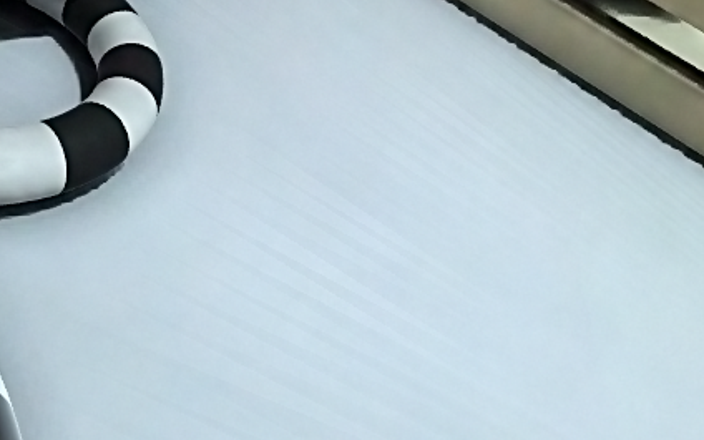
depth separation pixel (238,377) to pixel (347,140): 4 centimetres
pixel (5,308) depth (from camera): 10 centimetres
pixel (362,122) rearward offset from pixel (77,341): 6 centimetres
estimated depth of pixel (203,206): 12 centimetres
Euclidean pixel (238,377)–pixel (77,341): 2 centimetres
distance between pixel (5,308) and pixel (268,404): 3 centimetres
